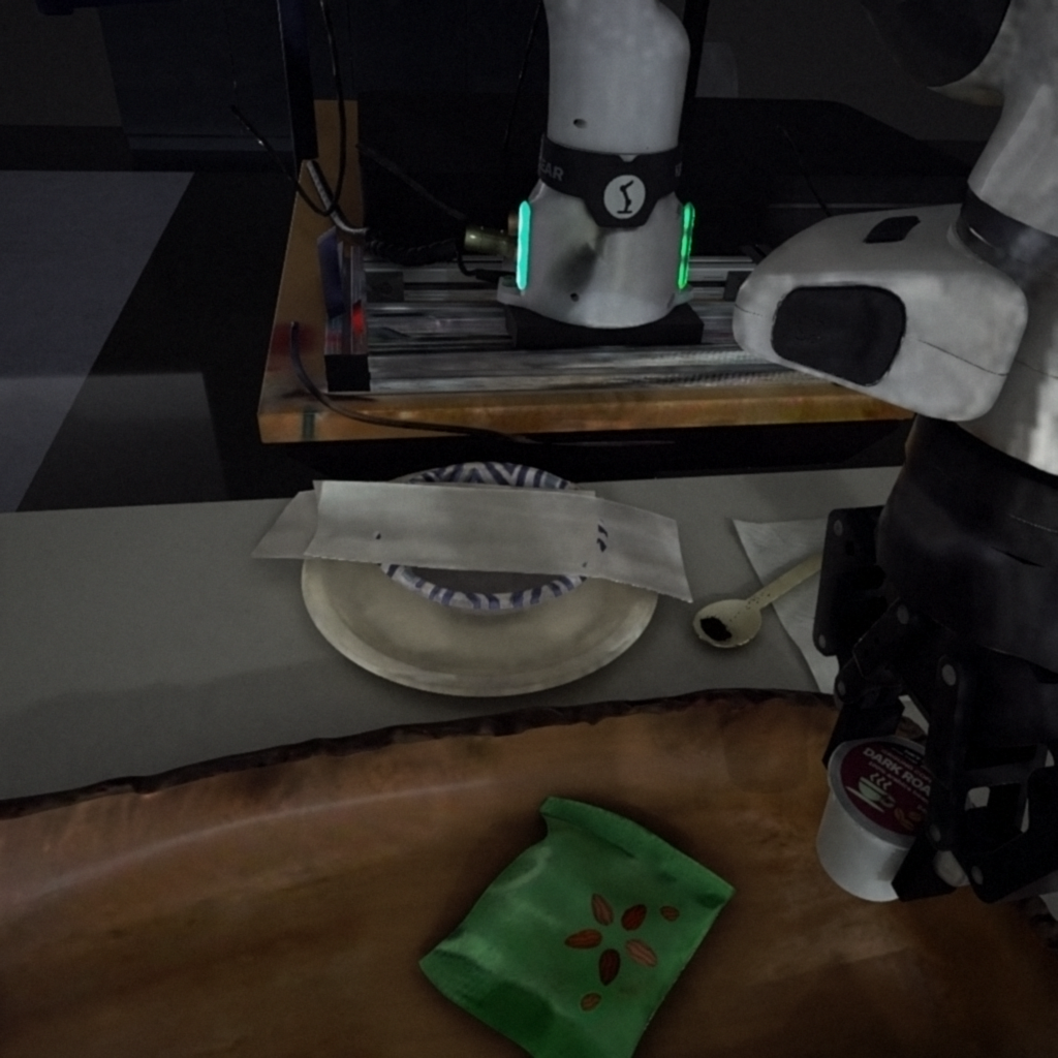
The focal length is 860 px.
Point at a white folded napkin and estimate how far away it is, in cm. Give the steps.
Position in the image: (493, 518)
Edge pixels: (318, 509), (680, 554)
Apparent size = √((680 - 318)² + (554 - 509)²) = 365 px
True size ≈ 23.2 cm
Depth = focal length × true size / apparent size = 860 × 23.2 / 365 = 54.7 cm
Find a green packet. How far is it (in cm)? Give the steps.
Position in the image: (608, 940)
Edge pixels: (507, 1036), (645, 828)
Apparent size = √((645 - 507)² + (1036 - 828)²) = 250 px
True size ≈ 10.3 cm
Depth = focal length × true size / apparent size = 860 × 10.3 / 250 = 35.4 cm
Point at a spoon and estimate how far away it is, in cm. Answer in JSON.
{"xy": [729, 620], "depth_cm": 53.4}
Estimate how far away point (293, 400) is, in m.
0.732
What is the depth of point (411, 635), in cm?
51.0
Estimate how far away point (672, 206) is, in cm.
73.9
